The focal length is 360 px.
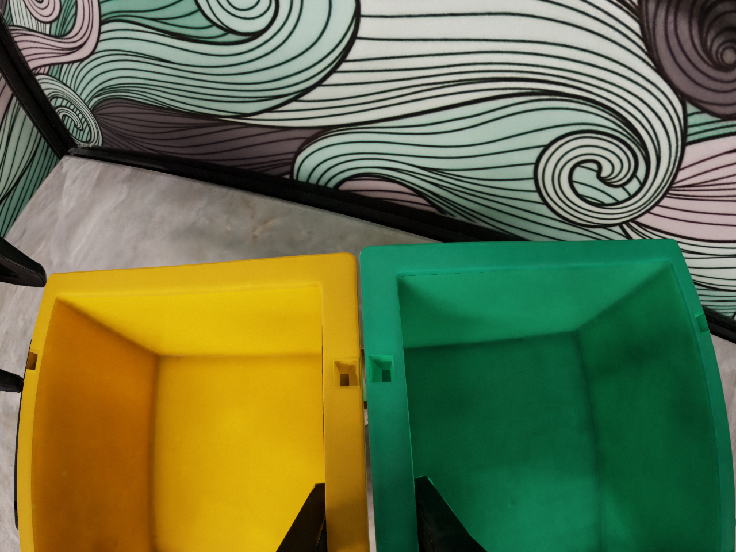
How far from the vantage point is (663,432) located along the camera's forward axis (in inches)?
3.66

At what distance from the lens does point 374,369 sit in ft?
0.296

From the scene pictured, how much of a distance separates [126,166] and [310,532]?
455 mm

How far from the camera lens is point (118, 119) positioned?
35.3cm

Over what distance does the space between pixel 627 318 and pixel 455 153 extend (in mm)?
195

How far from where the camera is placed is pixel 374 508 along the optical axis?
0.069 metres

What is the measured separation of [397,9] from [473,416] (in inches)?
9.37

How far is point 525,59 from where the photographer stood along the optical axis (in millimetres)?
184

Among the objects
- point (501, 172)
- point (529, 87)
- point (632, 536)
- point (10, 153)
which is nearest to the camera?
point (632, 536)

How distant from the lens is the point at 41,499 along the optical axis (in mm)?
66

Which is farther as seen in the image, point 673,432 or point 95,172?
point 95,172

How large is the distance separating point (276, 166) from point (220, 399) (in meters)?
0.264

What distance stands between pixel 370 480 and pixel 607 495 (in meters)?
0.148

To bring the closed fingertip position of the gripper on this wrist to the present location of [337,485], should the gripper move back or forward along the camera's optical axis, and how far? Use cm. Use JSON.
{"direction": "back", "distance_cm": 1.7}

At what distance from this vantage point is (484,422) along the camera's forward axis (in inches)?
5.72

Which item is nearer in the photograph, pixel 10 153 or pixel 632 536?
pixel 632 536

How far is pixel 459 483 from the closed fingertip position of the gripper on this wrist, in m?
0.066

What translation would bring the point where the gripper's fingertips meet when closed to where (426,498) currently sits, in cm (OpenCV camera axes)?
(1.3, -0.8, -1.5)

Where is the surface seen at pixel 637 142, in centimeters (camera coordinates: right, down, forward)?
(19.5, -9.6, 19.4)

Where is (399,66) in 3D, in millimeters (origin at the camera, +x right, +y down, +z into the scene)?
(22, -148, 222)

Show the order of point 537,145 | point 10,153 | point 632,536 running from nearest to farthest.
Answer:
point 632,536 → point 537,145 → point 10,153

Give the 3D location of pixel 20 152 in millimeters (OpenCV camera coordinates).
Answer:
(-542, -193, 343)

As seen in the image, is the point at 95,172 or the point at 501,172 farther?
the point at 95,172

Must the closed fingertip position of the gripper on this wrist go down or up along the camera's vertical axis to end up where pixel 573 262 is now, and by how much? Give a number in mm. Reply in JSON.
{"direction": "up", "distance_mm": 66}

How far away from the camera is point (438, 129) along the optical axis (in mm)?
258

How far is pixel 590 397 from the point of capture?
0.145m

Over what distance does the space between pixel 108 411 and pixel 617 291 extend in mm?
213
